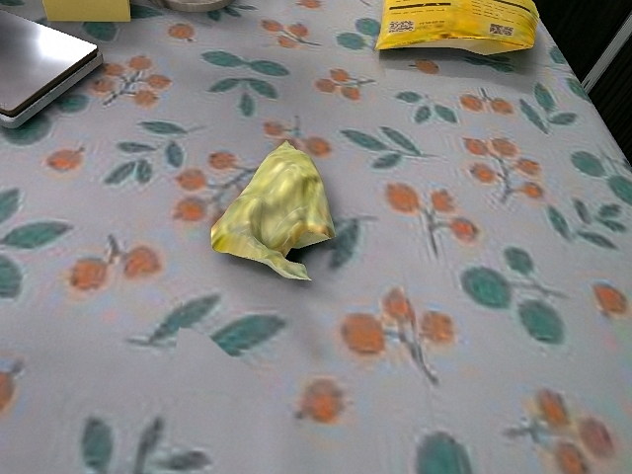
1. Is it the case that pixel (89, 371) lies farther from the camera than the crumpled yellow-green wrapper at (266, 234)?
no
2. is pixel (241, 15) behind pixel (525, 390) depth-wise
yes
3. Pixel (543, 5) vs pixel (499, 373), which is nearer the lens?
pixel (499, 373)
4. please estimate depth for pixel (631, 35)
approx. 112.5 centimetres
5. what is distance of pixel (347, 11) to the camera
approx. 52.6 centimetres
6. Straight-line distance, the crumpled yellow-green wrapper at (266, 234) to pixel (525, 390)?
approx. 18.0 centimetres
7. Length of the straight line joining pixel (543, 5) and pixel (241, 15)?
approx. 98.6 centimetres
